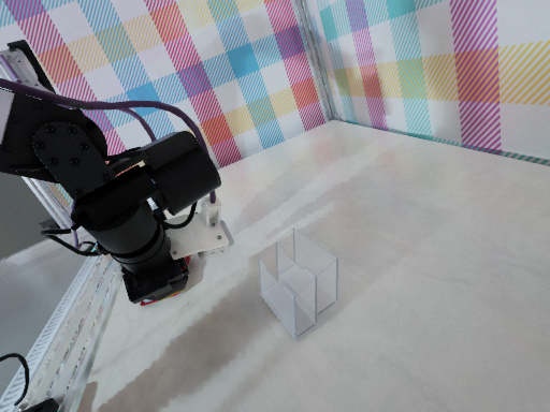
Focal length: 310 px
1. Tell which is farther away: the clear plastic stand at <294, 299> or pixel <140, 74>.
Pixel <140, 74>
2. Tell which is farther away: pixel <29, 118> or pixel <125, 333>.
Pixel <125, 333>
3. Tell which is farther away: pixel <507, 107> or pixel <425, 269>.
Pixel <507, 107>
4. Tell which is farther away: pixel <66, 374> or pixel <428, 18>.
Pixel <428, 18>
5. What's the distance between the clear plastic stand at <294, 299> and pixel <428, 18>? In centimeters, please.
59 cm
